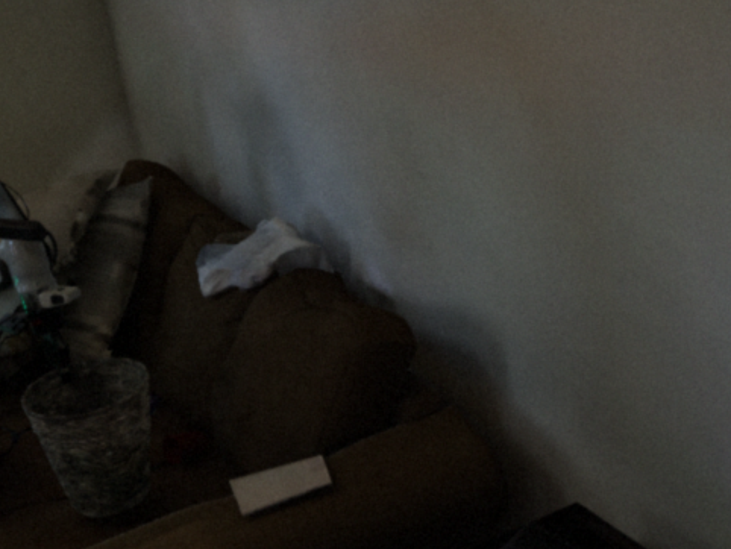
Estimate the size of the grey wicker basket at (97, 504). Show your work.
Real size ≈ 35.1 cm
Edges: (85, 360), (85, 515)
Size in the image = 515 - 360 = 155 px
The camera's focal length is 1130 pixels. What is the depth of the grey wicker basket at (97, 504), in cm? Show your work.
Distance from the camera = focal length × real size / size in the image = 1130 × 35.1 / 155 = 255.9 cm
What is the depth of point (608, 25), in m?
1.65
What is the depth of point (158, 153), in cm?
395.7
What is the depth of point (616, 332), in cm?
186.7
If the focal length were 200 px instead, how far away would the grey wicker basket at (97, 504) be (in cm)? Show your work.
Distance from the camera = focal length × real size / size in the image = 200 × 35.1 / 155 = 45.3 cm
